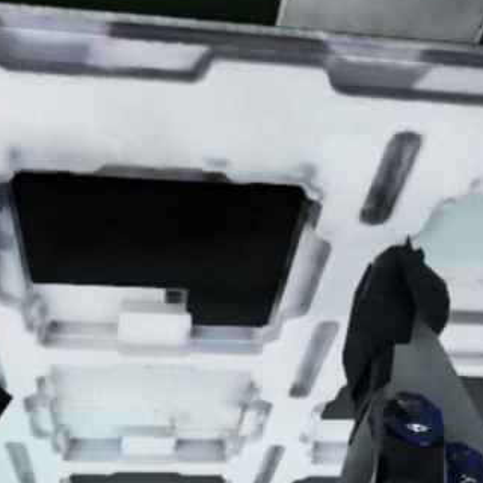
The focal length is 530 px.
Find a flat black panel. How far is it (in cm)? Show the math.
Location: (151, 227)
Opposite edges: (22, 243), (286, 258)
Size in the image = √((286 - 22)² + (258 - 243)²) = 264 px
True size ≈ 8.2 cm
Distance from the camera = focal length × true size / size in the image = 530 × 8.2 / 264 = 16.5 cm
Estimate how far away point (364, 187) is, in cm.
14.2
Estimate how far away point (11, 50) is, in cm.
11.8
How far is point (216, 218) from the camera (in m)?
0.156
